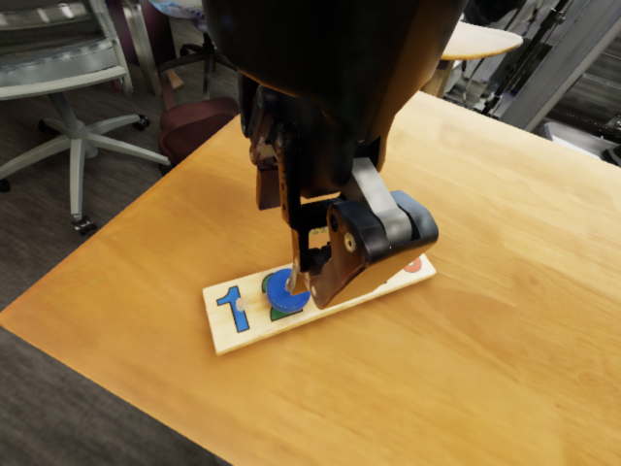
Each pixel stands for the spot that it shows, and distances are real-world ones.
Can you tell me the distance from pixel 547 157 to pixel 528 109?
123.7cm

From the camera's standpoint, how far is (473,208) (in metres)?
0.371

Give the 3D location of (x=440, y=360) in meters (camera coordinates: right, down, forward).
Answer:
(0.112, 0.110, 0.250)

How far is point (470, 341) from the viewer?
0.264 metres

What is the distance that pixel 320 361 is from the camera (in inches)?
9.20

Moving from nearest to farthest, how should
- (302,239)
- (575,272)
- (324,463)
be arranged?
1. (302,239)
2. (324,463)
3. (575,272)

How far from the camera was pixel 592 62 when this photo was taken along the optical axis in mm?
1106

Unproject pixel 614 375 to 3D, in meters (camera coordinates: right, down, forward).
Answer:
(0.282, 0.132, 0.268)

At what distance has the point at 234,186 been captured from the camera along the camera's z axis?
327 mm

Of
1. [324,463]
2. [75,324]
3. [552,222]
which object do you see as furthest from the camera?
[552,222]

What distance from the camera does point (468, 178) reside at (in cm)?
40.6

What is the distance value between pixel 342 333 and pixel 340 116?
209 mm

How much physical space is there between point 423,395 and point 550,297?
0.192 m

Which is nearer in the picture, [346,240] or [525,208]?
[346,240]

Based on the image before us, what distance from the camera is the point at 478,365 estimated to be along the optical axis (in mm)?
253

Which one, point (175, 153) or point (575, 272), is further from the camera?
point (175, 153)

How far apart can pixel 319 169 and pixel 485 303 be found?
10.87 inches

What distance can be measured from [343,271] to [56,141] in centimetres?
148.5

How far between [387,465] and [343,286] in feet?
0.603

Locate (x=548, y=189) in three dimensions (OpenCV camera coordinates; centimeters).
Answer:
(34.6, -6.3, 42.1)

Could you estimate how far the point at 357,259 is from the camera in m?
0.081

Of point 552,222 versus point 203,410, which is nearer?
point 203,410

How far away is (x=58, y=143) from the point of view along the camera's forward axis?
3.696 feet
